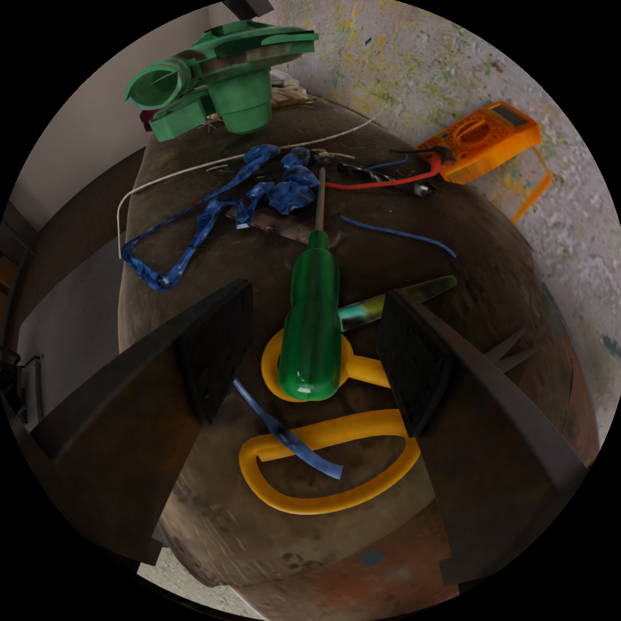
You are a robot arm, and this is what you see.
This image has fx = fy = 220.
**Question:** Compute the depth of the green handled screwdriver at [316, 368] in camera coordinates. Give it in cm.
**Answer:** 6.7 cm

**Question:** Tell me the distance from the camera to the crumpled blue tape at [294, 176]. Give it in cm.
**Answer:** 13.1 cm

**Question:** I need to know if pixel [182, 259] is closer than 6 cm to the camera. Yes or no?
**Answer:** no

